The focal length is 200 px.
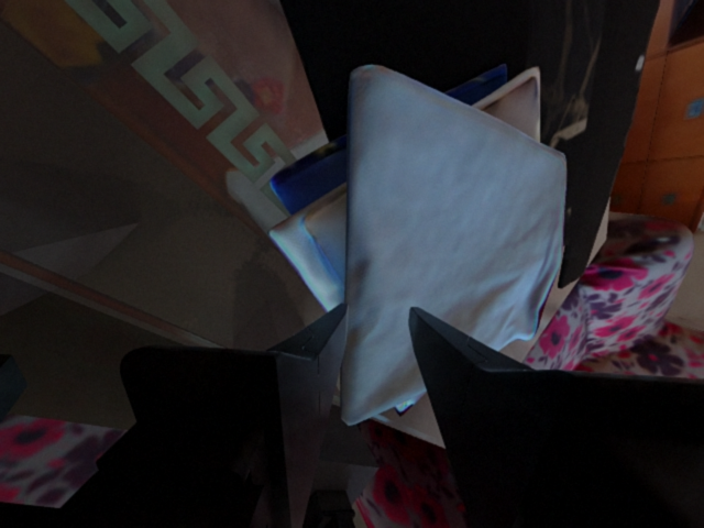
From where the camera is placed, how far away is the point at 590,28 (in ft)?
0.787

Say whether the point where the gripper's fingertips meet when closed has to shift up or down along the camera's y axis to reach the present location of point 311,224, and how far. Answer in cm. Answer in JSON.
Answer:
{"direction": "up", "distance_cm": 5.0}

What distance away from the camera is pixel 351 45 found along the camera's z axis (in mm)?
130

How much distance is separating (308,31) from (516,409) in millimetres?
190

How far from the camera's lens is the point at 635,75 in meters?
0.331

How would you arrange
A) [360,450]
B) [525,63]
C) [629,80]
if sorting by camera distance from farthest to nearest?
1. [629,80]
2. [360,450]
3. [525,63]

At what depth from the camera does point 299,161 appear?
130 millimetres

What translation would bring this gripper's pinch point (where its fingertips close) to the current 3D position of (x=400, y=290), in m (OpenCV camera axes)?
(0.021, -0.007, 0.039)

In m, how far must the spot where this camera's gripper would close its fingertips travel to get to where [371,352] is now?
0.058

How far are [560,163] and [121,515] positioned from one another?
338 mm

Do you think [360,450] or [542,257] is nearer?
[542,257]

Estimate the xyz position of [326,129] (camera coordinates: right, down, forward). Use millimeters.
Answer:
(-18, -91, 138)

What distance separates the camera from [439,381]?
0.071m

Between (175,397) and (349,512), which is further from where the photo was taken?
(349,512)

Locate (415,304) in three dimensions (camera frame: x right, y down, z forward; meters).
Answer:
(0.049, 0.031, 0.156)

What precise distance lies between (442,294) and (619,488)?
14.5 centimetres

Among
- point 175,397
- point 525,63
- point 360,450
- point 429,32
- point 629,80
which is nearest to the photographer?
point 175,397

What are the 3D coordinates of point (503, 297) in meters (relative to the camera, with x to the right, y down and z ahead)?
(0.163, 0.036, 0.220)

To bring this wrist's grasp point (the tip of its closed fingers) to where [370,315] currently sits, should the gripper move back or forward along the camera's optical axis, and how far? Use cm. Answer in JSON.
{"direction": "forward", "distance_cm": 3.4}

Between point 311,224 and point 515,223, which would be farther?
point 515,223

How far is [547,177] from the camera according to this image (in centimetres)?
20.3

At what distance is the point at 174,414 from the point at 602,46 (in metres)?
0.521

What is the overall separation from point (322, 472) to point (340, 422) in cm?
8.7

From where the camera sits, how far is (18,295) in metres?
0.253

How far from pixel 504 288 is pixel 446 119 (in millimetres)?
180

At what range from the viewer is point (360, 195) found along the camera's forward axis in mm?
117

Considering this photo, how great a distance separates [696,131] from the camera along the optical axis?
931 millimetres
